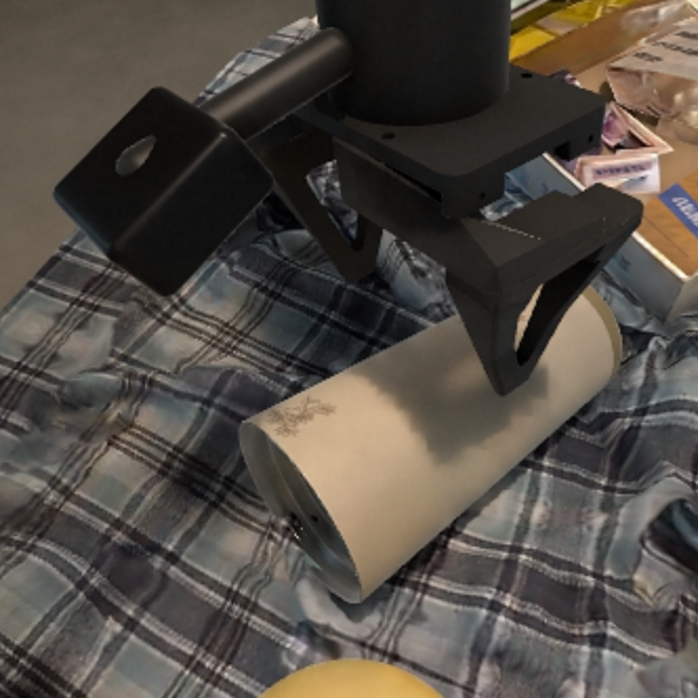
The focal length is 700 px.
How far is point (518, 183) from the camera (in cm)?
43.6
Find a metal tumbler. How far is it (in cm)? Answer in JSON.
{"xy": [400, 455], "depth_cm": 26.5}
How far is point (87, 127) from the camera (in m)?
1.713
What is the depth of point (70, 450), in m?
0.341
